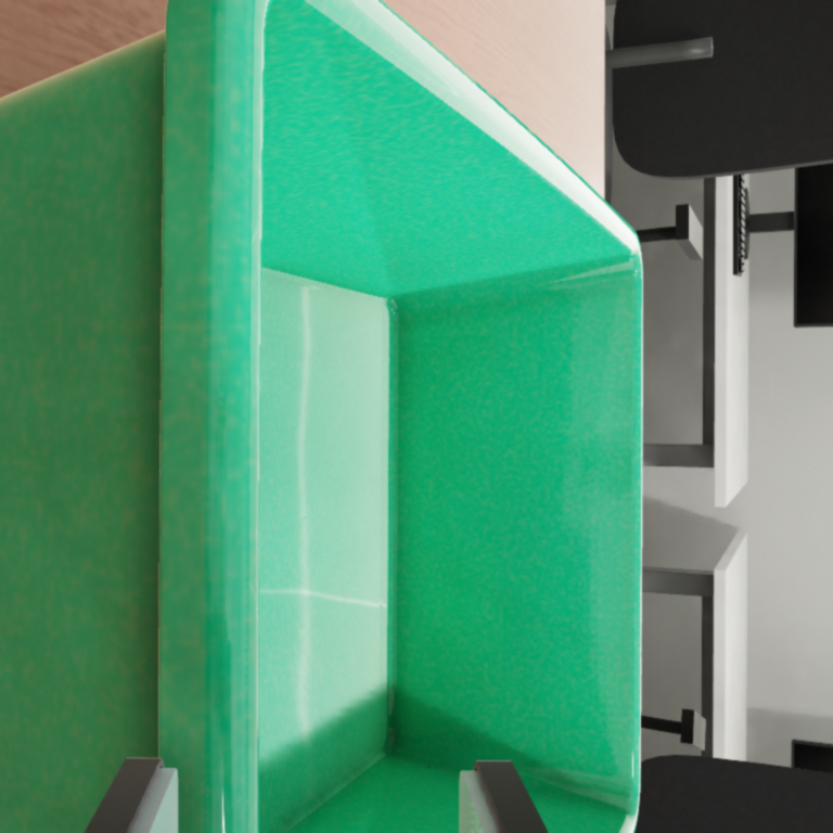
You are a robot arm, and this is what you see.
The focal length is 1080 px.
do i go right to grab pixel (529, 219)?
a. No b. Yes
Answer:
b.
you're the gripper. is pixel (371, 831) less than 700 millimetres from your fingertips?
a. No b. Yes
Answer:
b.
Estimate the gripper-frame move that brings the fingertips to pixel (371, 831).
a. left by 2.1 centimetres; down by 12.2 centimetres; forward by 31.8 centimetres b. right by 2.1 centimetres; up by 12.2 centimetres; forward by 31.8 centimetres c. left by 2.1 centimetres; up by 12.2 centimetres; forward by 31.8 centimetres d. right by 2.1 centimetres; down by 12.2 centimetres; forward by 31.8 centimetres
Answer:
d.
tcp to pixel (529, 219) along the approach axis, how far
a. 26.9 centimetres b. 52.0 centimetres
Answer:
a.
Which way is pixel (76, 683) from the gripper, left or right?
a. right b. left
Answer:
b.
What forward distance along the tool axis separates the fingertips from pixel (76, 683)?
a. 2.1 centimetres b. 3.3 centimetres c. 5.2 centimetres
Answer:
c.
